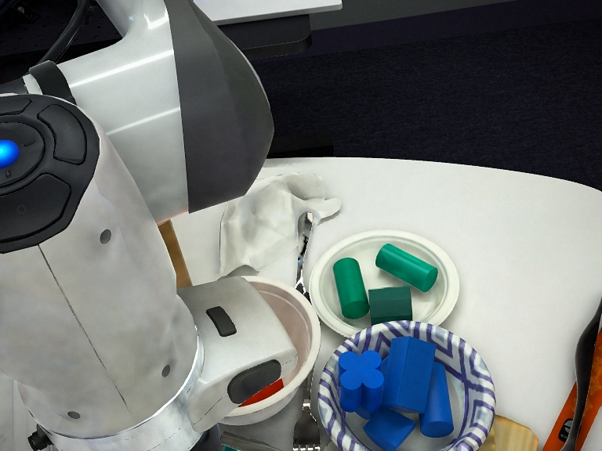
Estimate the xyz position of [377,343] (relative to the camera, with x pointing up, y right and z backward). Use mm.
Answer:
(-109, 71, -660)

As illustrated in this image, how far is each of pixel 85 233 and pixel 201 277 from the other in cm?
53.7

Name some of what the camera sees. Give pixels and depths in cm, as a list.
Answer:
- white crumpled tissue [277,204]: 81.3 cm
- blue clover block [364,377]: 58.4 cm
- metal fork [306,431]: 62.8 cm
- green cylinder [359,301]: 69.6 cm

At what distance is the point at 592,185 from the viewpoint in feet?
6.192

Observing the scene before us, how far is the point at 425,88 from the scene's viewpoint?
2.296 meters

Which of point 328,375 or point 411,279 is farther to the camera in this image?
point 411,279

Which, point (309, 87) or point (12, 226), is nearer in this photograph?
point (12, 226)

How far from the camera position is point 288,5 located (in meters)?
0.890

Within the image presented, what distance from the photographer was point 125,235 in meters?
0.267

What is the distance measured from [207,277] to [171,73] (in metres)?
0.460

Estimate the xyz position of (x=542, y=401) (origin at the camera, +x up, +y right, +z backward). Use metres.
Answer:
(-0.156, 0.214, -0.629)

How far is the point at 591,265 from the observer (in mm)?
732

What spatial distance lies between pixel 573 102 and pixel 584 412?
5.679 ft

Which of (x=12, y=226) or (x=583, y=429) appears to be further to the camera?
(x=583, y=429)

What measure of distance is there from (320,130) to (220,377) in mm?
1893

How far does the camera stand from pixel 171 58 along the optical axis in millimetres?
347

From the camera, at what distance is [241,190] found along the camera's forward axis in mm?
378

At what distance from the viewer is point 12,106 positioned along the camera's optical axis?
27.0cm
